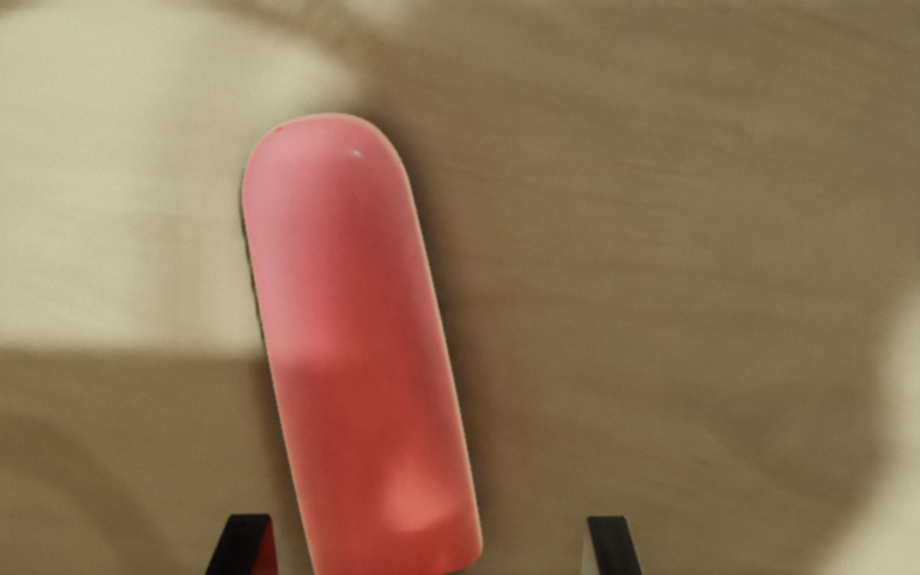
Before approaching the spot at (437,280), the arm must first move 0.1 centimeters to the right and 3.4 centimeters up.
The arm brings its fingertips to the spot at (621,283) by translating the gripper 4.3 centimeters to the right, 3.3 centimeters up and 4.9 centimeters forward.
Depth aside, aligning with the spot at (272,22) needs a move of 3.2 centimeters to the left and 9.0 centimeters up.
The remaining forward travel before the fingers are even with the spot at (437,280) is 4.8 centimeters.
